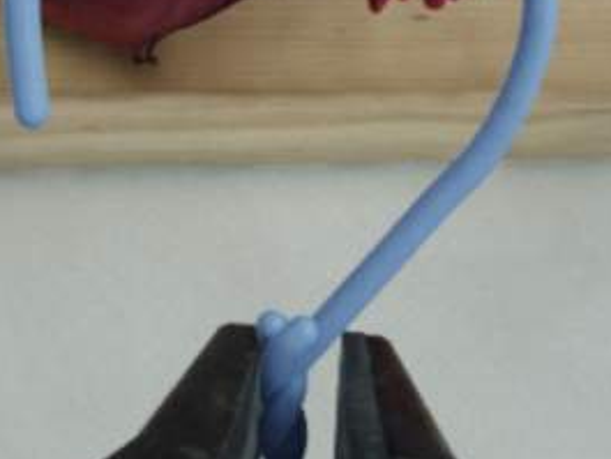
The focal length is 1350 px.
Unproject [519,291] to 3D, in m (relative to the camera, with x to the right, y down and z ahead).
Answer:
(0.100, 0.029, 0.631)

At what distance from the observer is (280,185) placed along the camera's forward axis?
63.2cm

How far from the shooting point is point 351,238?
0.626 meters

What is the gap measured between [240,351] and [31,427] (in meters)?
0.434

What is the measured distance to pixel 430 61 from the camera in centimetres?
67.9

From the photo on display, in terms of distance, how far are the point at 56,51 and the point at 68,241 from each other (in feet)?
0.320

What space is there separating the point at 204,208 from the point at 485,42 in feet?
0.591

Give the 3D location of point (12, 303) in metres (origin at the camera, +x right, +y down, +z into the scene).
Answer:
(-0.123, 0.031, 0.576)

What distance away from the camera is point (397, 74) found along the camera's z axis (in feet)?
2.198

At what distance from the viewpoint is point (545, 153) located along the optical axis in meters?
0.665

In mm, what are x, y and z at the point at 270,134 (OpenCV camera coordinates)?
(-16, -43, 612)

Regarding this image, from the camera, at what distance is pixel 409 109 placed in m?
0.611

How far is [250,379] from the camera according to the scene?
0.128 meters

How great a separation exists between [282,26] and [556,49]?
0.146 meters

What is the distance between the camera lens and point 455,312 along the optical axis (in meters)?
0.618

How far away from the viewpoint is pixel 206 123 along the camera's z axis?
1.955 feet
